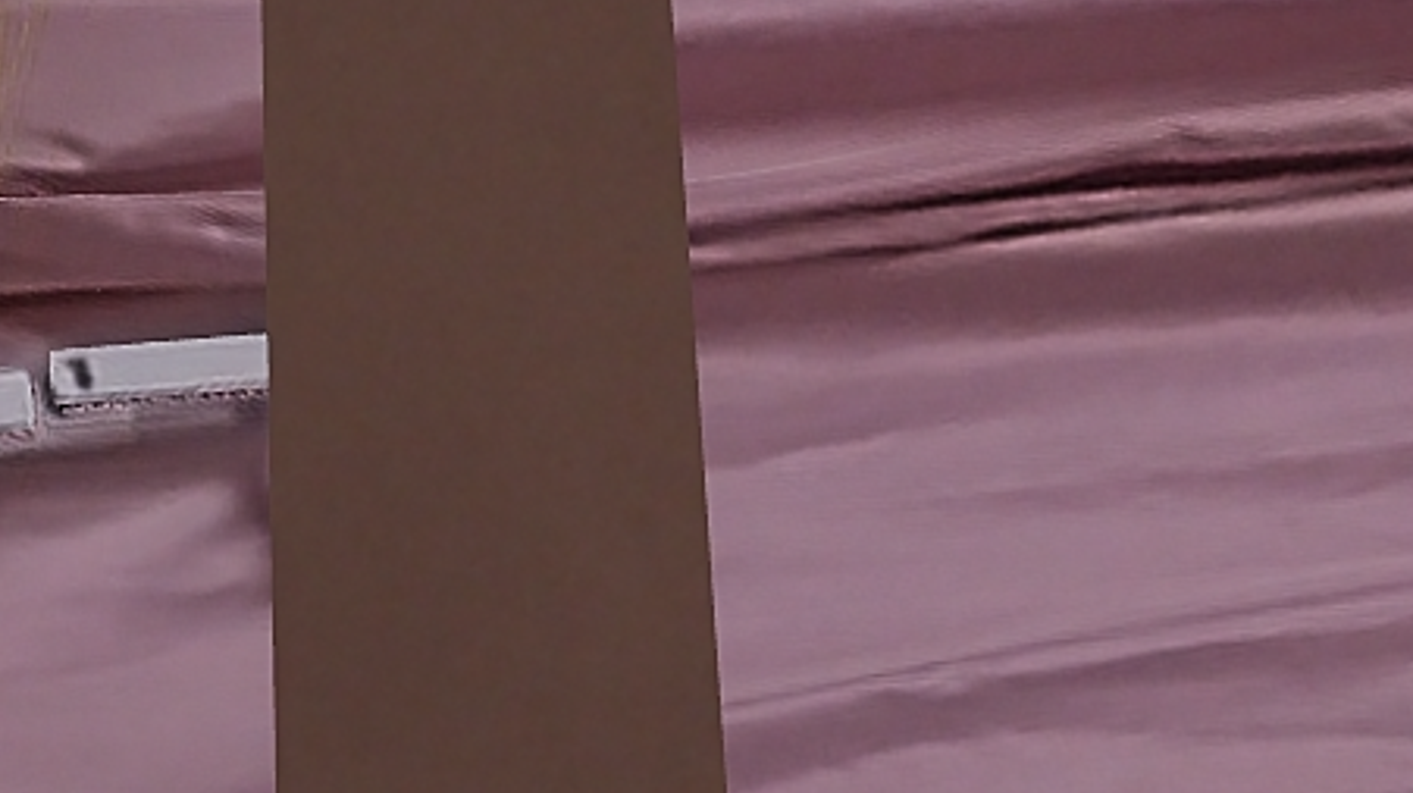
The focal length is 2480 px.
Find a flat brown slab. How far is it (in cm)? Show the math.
Position in the image: (427, 650)
Edges: (269, 427), (701, 419)
Span in pixels = √((701 − 269)² + (427 − 419)²) = 432 px
Real span ≈ 1.3 cm
Depth = focal length × real span ÷ span in pixels = 2480 × 1.3 ÷ 432 = 7.5 cm
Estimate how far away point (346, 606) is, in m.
0.07
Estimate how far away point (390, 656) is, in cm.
7.3
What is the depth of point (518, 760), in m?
0.07
